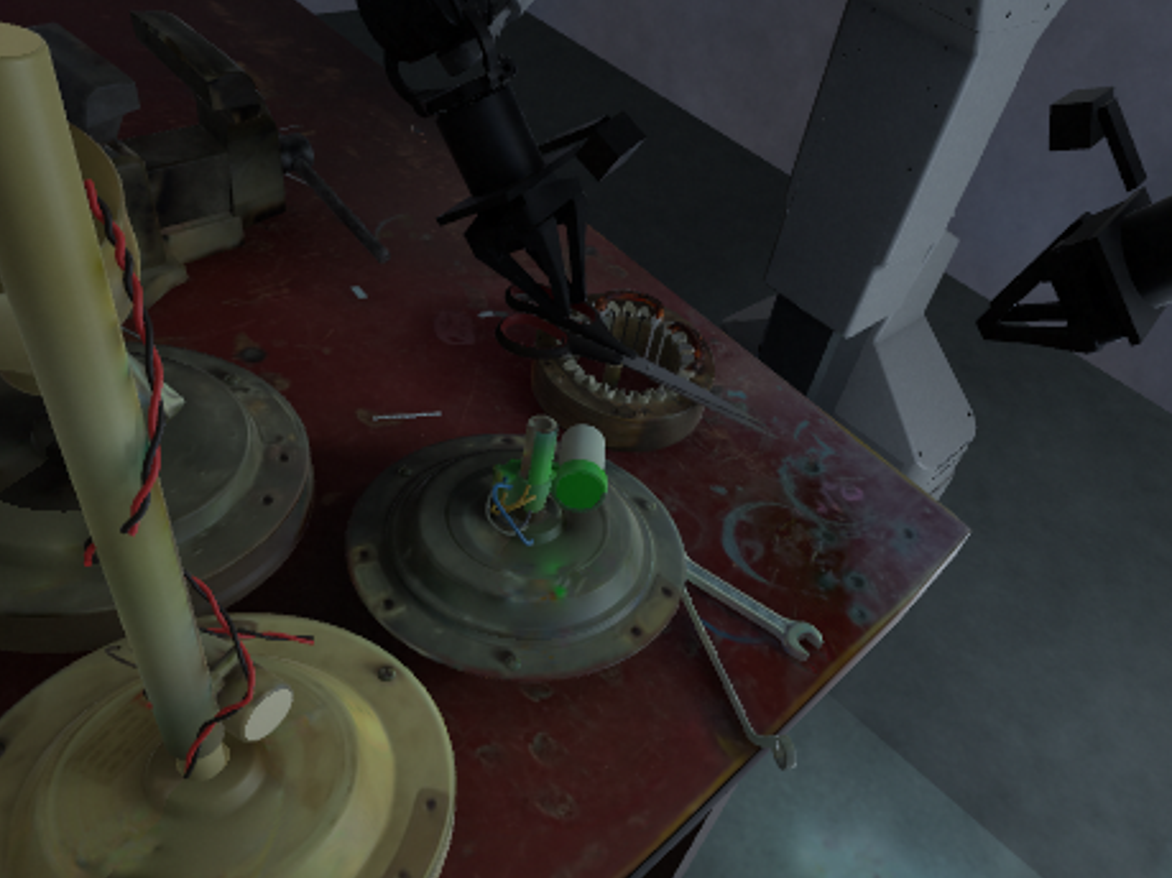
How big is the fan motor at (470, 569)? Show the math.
Real span ~ 20.3 cm
Endpoints: (360, 599), (670, 515)
Span in the image = sqrt((670 - 360)**2 + (599 - 515)**2) = 321 px
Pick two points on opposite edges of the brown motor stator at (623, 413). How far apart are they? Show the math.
Real span ~ 12.9 cm
Endpoints: (531, 379), (685, 436)
Span in the image = sqrt((685 - 531)**2 + (436 - 379)**2) = 164 px
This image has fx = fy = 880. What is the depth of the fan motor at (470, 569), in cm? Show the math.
Distance from the camera = focal length * real span / span in the image = 880 * 20.3 / 321 = 55.7 cm
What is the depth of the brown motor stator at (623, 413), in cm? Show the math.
Distance from the camera = focal length * real span / span in the image = 880 * 12.9 / 164 = 69.2 cm
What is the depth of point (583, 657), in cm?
49.0
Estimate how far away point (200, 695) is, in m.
0.330
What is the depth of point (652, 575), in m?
0.544
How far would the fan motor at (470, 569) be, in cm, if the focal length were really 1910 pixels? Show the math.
Distance from the camera = focal length * real span / span in the image = 1910 * 20.3 / 321 = 120.8 cm
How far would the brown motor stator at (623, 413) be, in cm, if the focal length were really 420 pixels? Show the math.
Distance from the camera = focal length * real span / span in the image = 420 * 12.9 / 164 = 33.0 cm
